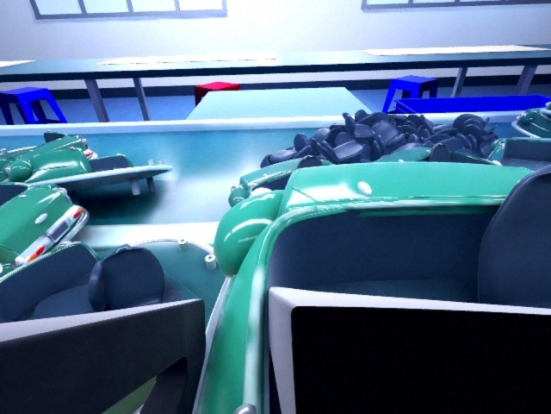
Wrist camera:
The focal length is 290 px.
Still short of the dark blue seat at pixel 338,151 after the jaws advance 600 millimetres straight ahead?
no
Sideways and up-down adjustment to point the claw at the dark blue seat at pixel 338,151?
105 millimetres right / 65 millimetres up
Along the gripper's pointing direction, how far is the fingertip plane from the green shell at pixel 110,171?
267 millimetres
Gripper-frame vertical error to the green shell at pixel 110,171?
36 millimetres up
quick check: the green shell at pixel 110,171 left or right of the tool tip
left
